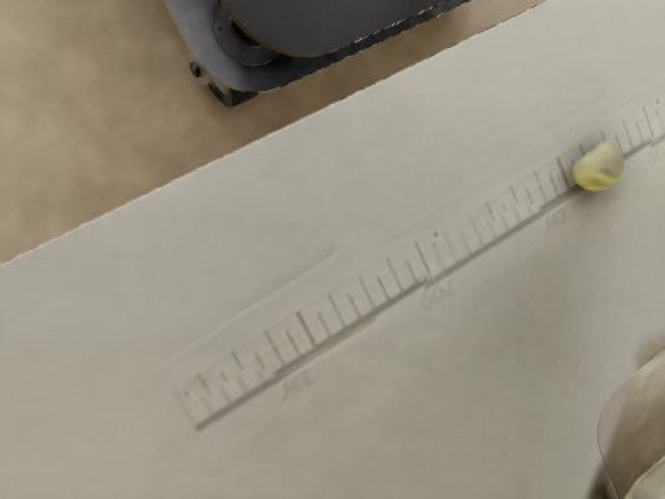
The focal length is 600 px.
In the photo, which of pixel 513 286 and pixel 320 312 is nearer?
pixel 320 312

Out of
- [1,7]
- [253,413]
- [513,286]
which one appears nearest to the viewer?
[253,413]

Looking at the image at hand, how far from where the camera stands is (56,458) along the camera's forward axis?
0.146 metres

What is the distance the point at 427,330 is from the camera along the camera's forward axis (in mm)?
182

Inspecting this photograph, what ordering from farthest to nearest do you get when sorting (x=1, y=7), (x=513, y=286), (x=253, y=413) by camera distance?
(x=1, y=7), (x=513, y=286), (x=253, y=413)

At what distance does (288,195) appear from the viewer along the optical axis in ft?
0.535

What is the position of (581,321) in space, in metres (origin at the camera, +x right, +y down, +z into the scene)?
(0.084, 0.024, 0.204)

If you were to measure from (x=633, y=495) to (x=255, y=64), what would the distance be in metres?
0.583

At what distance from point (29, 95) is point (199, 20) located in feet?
0.959

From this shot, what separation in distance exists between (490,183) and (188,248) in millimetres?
94

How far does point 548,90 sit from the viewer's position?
19.3cm

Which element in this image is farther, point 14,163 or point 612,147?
point 14,163

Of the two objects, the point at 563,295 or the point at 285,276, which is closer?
the point at 285,276

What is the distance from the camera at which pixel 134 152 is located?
2.778 feet

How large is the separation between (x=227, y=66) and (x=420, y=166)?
1.794 feet

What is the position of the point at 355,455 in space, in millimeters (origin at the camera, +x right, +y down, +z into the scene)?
(7, 60, 175)

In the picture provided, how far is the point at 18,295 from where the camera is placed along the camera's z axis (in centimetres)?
14.1

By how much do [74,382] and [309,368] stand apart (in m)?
0.061

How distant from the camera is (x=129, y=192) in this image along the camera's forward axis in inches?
33.37

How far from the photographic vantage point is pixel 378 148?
17.2cm

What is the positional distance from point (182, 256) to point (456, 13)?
0.990m

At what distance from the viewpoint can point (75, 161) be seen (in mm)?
820

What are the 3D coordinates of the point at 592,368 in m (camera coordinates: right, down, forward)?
(0.090, 0.041, 0.207)
